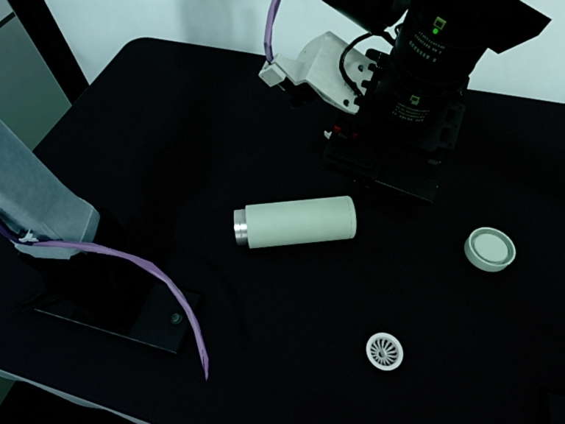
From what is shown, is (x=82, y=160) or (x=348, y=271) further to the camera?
(x=82, y=160)

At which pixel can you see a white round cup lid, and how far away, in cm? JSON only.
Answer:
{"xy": [494, 249], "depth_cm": 50.9}

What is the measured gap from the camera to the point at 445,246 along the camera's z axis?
1.748ft

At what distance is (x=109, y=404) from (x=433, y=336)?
1.290 feet

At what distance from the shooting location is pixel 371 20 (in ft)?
0.80

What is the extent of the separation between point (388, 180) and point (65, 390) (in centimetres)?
43.6

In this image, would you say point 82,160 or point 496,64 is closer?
point 82,160

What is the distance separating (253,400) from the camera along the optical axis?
1.399 ft

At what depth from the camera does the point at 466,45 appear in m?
0.22

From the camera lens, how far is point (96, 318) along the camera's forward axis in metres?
0.44

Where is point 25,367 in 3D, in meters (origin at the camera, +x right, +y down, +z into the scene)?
(-0.311, 0.188, 0.451)

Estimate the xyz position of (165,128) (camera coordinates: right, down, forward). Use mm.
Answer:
(-213, -152, 679)

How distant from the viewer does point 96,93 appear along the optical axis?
739 mm

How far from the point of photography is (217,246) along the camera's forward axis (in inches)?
21.26

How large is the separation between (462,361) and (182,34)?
81.5 cm

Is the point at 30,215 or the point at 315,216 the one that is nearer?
the point at 30,215

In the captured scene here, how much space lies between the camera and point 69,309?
0.47 meters

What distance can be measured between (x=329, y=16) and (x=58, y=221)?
0.60m
